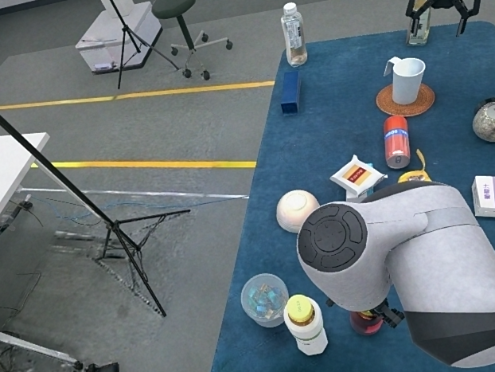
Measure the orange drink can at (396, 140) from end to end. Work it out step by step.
True size ≈ 14.8 cm
Edge pixels: (395, 115), (398, 168)
Size in pixels = √((398 - 395)² + (168 - 115)²) = 53 px
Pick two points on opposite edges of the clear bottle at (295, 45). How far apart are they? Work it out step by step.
True size ≈ 17.2 cm
Edge pixels: (291, 15), (299, 65)
Size in pixels = √((299 - 291)² + (65 - 15)²) = 51 px
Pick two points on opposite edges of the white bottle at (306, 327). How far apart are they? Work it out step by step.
True size ≈ 5.6 cm
Edge pixels: (291, 333), (322, 322)
Size in pixels = √((322 - 291)² + (333 - 322)²) = 33 px
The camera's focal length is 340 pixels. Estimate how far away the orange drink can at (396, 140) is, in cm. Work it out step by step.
Depth = focal length × true size / size in pixels = 340 × 14.8 / 53 = 94.9 cm
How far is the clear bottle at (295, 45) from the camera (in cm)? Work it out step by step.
Depth = focal length × true size / size in pixels = 340 × 17.2 / 51 = 114.7 cm
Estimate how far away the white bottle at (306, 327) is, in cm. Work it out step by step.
Depth = focal length × true size / size in pixels = 340 × 5.6 / 33 = 57.7 cm
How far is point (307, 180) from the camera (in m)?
0.949
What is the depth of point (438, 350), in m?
0.298
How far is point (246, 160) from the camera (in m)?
2.053
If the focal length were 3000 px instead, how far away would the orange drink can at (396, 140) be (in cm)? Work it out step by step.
Depth = focal length × true size / size in pixels = 3000 × 14.8 / 53 = 837.7 cm
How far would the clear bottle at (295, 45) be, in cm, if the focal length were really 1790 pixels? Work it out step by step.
Depth = focal length × true size / size in pixels = 1790 × 17.2 / 51 = 603.7 cm
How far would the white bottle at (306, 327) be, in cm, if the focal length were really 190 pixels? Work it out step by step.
Depth = focal length × true size / size in pixels = 190 × 5.6 / 33 = 32.2 cm
